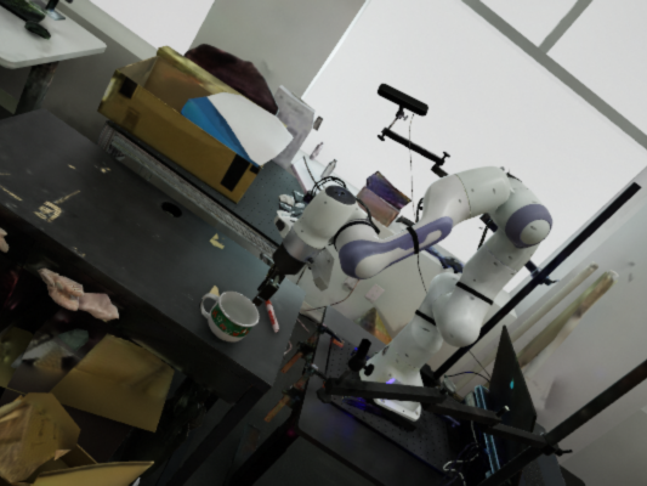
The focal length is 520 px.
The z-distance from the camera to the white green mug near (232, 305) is 1.42 m.
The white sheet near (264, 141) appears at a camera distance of 1.83 m.
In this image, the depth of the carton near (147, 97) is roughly 1.64 m.
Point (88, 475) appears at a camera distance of 1.23 m.
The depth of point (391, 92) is 1.65 m.
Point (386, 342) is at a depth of 2.98 m.
